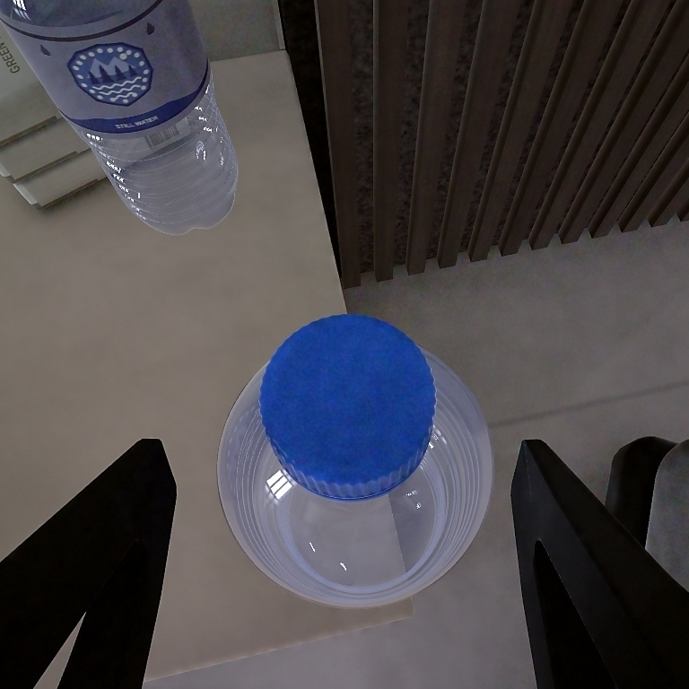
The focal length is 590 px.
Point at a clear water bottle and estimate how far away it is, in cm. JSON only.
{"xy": [154, 115], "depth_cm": 24.0}
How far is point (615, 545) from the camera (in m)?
0.068
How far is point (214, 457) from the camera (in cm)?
28.5
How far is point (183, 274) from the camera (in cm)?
32.2
